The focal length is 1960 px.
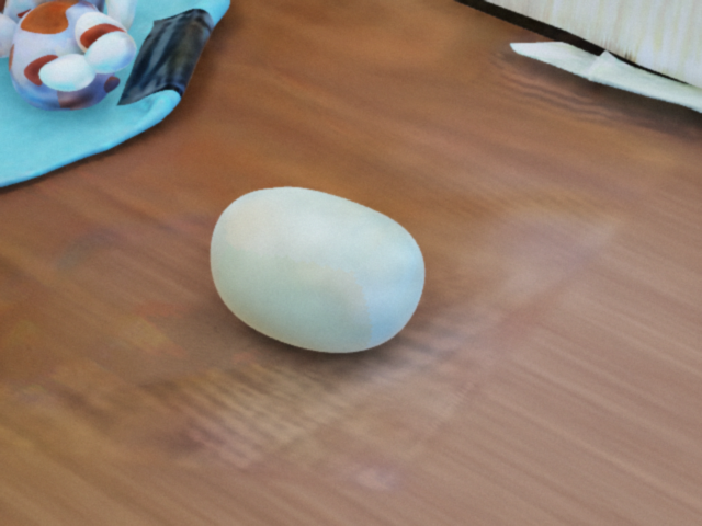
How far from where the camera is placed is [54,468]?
464 millimetres

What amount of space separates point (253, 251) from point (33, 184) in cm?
10.9

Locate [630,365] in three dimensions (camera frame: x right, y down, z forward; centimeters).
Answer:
(7.0, 2.6, 49.0)

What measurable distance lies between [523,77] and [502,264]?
0.322 feet

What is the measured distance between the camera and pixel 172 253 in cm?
53.3

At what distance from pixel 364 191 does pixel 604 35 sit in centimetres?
10.2

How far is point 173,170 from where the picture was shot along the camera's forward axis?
56.6 centimetres

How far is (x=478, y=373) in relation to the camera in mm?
489

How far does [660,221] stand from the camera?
0.540 m

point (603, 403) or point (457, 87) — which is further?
point (457, 87)

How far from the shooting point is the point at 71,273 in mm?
527

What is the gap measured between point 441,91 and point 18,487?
0.204m

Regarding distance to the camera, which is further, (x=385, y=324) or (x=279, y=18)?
(x=279, y=18)

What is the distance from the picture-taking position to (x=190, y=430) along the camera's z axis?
474mm

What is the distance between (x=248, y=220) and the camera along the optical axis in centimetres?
48.3

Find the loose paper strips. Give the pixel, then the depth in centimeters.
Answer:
(677, 94), 58.6 centimeters

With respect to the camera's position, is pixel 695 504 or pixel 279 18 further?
pixel 279 18

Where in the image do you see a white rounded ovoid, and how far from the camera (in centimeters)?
(290,284), 47.5 centimeters

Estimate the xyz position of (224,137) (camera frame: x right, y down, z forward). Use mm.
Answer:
(-37, -37, 580)
